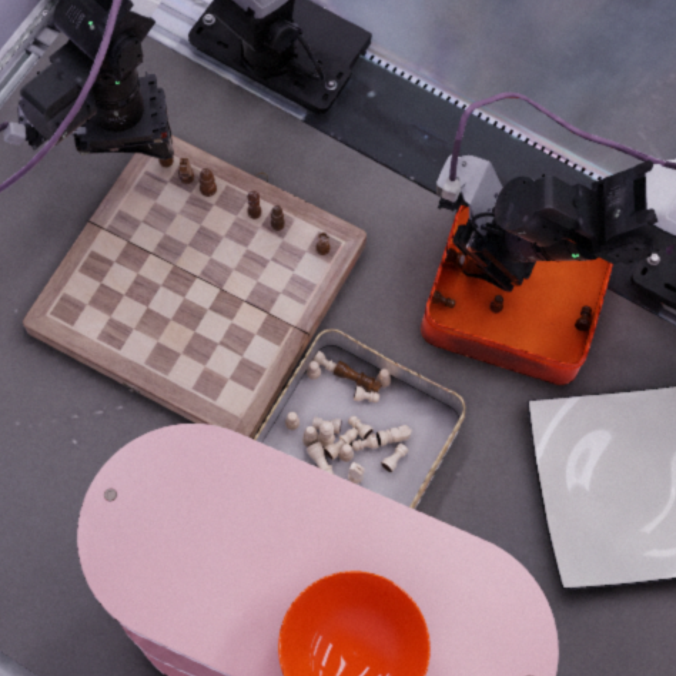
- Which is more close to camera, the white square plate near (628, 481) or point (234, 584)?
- point (234, 584)
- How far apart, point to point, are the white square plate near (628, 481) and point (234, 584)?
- 0.6 m
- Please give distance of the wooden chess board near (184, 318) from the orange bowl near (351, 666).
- 0.6 m
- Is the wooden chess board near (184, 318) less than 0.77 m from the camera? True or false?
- false
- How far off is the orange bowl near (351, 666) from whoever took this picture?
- 1.0 m
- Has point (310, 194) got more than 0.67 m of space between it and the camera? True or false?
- true
